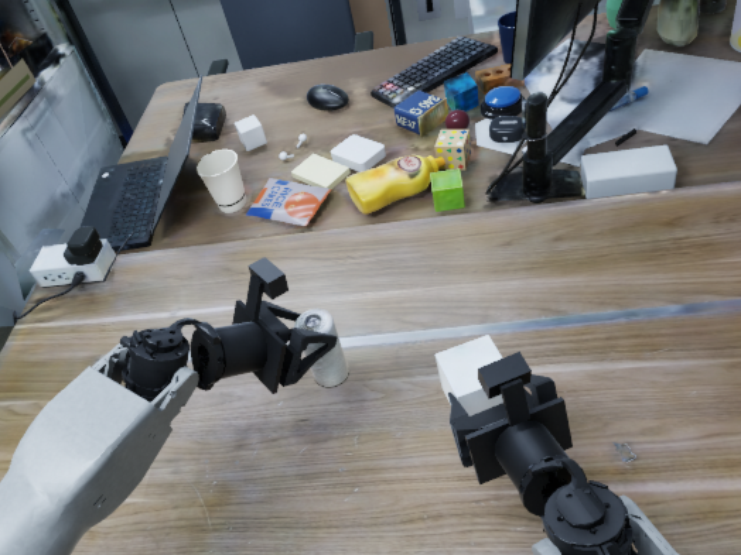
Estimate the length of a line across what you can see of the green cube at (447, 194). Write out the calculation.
Physical span ≈ 7.3 cm
Edges: (444, 171), (450, 210)
Span in the image = √((450 − 444)² + (210 − 171)²) = 39 px
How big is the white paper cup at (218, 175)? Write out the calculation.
Physical span ≈ 12.8 cm
Edges: (213, 151), (227, 213)
Span in the image = √((227 − 213)² + (213 − 151)²) = 64 px
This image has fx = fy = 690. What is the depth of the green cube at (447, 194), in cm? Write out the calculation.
Depth = focal length × physical span ÷ span in the image = 690 × 7.3 ÷ 39 = 129.2 cm
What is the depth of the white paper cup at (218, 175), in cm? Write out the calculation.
Depth = focal length × physical span ÷ span in the image = 690 × 12.8 ÷ 64 = 138.0 cm
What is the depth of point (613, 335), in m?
0.94
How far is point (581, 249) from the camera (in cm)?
106.2
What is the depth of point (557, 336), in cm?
95.9
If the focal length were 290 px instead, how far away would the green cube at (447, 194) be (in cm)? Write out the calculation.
Depth = focal length × physical span ÷ span in the image = 290 × 7.3 ÷ 39 = 54.3 cm
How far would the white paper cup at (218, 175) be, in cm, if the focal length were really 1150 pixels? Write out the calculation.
Depth = focal length × physical span ÷ span in the image = 1150 × 12.8 ÷ 64 = 230.0 cm
